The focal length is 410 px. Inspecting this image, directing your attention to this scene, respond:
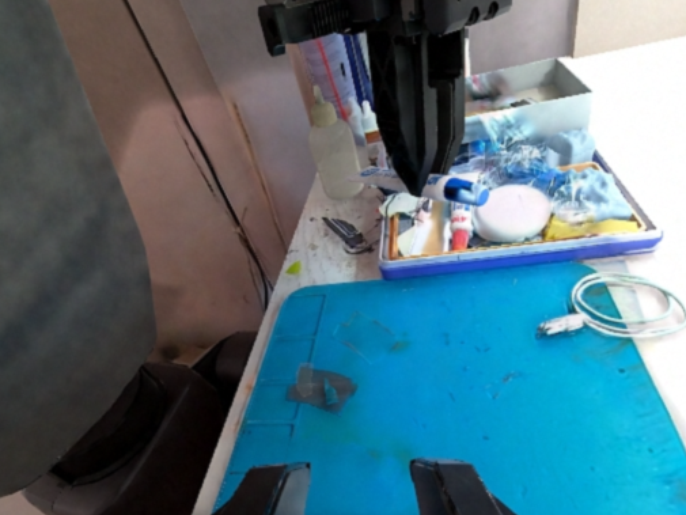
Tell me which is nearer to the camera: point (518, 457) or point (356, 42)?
point (518, 457)

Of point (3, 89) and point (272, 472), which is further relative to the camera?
point (3, 89)

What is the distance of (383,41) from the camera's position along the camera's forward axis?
16.7 cm

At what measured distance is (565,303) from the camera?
220 mm

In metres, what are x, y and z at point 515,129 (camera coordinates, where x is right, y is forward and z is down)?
(0.132, 0.310, -0.097)

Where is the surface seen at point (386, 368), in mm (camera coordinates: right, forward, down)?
(24, 218, 61)

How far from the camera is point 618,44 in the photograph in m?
0.489

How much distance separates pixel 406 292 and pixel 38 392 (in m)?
0.210

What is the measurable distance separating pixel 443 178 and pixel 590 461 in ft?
0.445

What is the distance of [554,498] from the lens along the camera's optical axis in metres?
0.150

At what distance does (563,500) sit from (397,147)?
0.159 metres

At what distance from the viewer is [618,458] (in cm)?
15.5

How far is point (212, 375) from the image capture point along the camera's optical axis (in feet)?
1.374

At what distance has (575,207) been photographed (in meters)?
0.252

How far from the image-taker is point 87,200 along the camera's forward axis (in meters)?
0.225

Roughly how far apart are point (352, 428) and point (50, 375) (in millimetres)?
164

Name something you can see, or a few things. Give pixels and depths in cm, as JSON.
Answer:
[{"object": "open box", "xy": [539, 118], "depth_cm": 30.3}, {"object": "white cable", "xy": [552, 324], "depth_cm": 20.5}]

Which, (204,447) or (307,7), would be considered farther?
(204,447)
